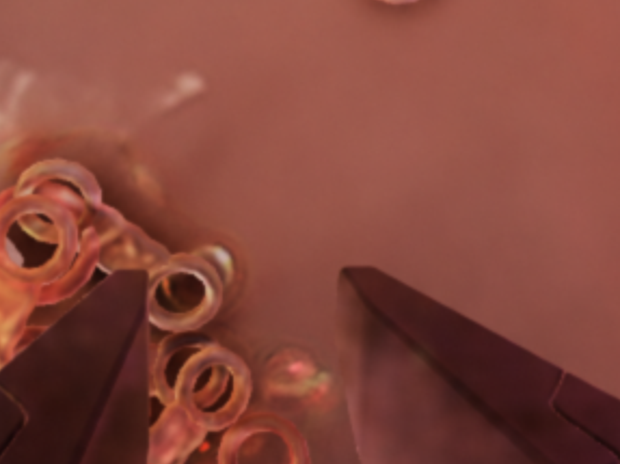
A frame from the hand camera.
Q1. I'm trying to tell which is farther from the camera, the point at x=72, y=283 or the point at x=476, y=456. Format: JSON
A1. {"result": "point at x=72, y=283"}

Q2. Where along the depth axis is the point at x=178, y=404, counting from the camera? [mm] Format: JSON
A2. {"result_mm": 224}

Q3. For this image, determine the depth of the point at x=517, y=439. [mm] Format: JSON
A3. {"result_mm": 70}

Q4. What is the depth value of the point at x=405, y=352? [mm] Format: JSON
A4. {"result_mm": 88}

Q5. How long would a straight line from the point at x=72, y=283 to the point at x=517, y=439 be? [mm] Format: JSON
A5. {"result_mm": 153}

